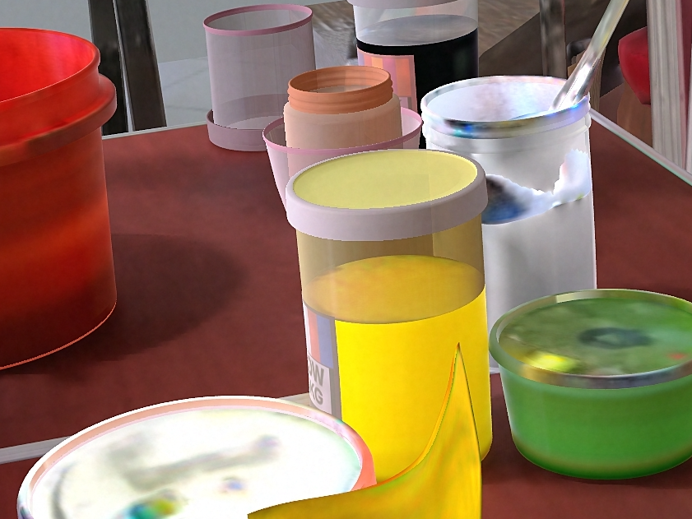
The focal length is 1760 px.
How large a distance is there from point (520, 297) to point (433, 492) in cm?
49.2

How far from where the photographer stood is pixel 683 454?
0.899 meters

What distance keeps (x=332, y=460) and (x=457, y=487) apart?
12.3cm

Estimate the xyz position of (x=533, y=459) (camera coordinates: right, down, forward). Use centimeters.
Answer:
(9.7, 10.4, 91.2)

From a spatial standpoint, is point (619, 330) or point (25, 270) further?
point (25, 270)

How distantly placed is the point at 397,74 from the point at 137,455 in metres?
0.706

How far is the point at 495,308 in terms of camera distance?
101.4 centimetres

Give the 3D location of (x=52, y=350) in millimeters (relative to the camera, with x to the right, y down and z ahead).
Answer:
(-185, 57, 1104)

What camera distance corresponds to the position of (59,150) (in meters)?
1.076

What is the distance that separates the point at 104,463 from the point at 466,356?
261 millimetres

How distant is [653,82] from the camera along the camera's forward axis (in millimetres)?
2723

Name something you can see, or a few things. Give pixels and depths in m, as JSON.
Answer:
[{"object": "stirring stick", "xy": [612, 16], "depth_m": 0.998}]

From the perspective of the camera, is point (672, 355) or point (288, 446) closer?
point (288, 446)

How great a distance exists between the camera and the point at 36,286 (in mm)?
1084

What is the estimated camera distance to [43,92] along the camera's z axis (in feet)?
3.445

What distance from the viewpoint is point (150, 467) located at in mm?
675

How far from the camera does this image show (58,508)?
25.54 inches
